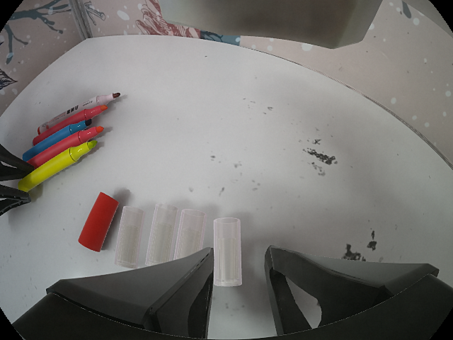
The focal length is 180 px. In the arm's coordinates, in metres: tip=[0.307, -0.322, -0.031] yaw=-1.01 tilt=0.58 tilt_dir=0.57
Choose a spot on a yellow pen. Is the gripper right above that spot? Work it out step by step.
Yellow pen: pixel (31, 181)
Going straight down, the gripper lands at: (239, 259)
Gap right in the picture ≈ -0.202 m
Gap up in the picture ≈ 0.041 m
Picture right, in the arm's axes = (cos(yaw), sin(yaw)) = (cos(-1.01), sin(-1.01)) = (0.532, -0.847)
Picture up, in the arm's axes = (-sin(yaw), cos(yaw)) = (0.847, 0.532)
Move = gap right × picture right + gap up × picture up = -0.202 × (0.532, -0.847) + 0.041 × (0.847, 0.532) = (-0.073, 0.193) m
New position = tip + move = (0.307, -0.322) + (-0.073, 0.193) = (0.234, -0.129) m
Length of the move = √((-0.073)² + 0.193²) = 0.206 m
Lined up (within 0.02 m)? 0.206 ≥ 0.02, so no
